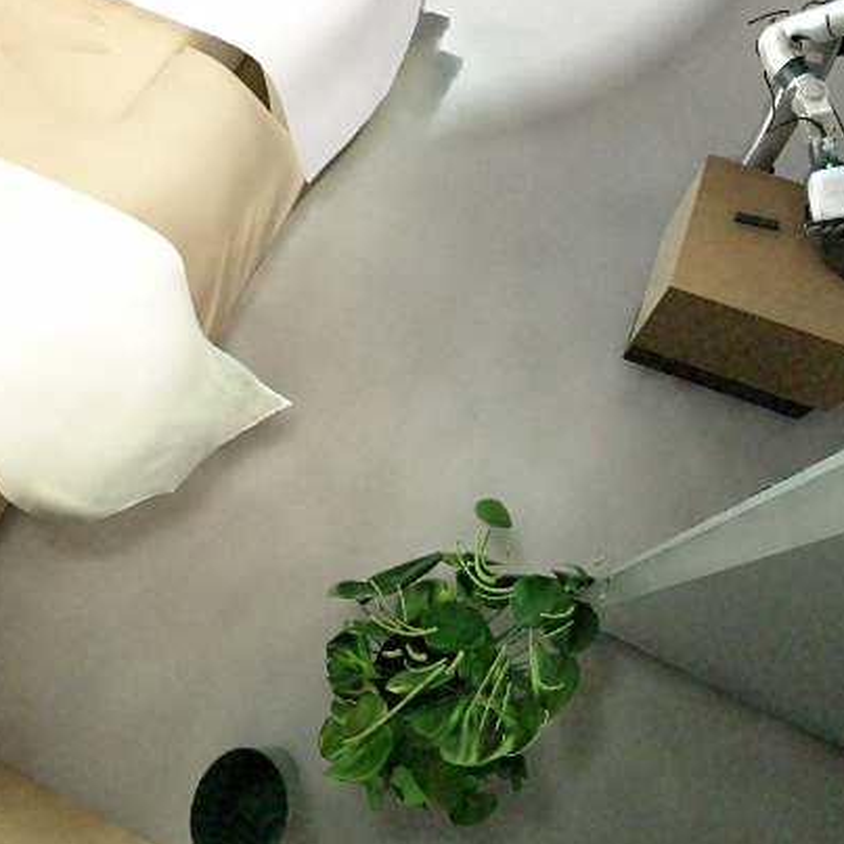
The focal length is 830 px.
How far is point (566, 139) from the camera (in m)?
2.282
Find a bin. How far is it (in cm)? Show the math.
Location: (225, 824)
Edges: (192, 803), (295, 803)
Apparent size = 295 - 192 = 103 px
Physical size ≈ 18.5 cm
Depth = focal length * physical size / apparent size = 830 * 18.5 / 103 = 149.1 cm
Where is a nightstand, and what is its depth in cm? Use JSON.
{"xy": [752, 300], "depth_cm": 162.4}
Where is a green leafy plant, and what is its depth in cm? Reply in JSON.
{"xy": [468, 711], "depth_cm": 134.3}
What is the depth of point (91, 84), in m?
1.734
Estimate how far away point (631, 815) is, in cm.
173.0
